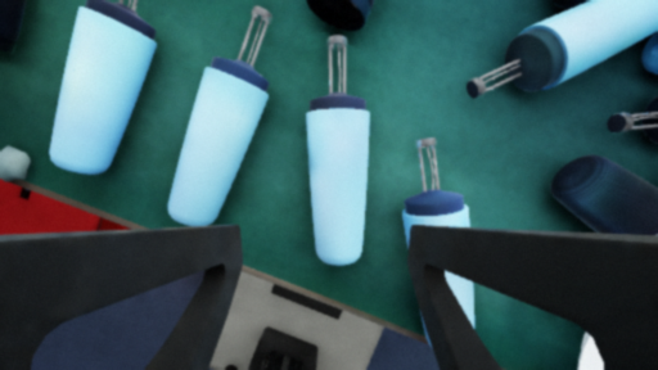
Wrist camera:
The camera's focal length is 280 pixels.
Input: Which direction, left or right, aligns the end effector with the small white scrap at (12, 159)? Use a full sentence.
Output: In this image, the small white scrap at (12, 159) sits on the gripper's left.
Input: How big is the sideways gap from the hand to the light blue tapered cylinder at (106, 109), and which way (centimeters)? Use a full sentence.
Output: Taken left-right from the claw, the light blue tapered cylinder at (106, 109) is located 12.2 centimeters left.
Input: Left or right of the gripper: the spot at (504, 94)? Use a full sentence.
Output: With respect to the fingers, the spot at (504, 94) is located on the right.
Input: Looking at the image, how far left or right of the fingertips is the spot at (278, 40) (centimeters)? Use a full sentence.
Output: The off-center distance of the spot at (278, 40) from the gripper centerline is 3.1 centimeters left.
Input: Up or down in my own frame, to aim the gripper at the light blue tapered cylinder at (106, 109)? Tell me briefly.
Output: Move up.
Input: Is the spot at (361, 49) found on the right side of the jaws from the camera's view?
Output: yes
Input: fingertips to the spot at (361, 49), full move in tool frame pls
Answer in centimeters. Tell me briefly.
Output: Move 2.2 centimeters right, 7.9 centimeters up and 10.9 centimeters forward.
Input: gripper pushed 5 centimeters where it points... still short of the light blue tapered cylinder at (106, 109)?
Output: yes
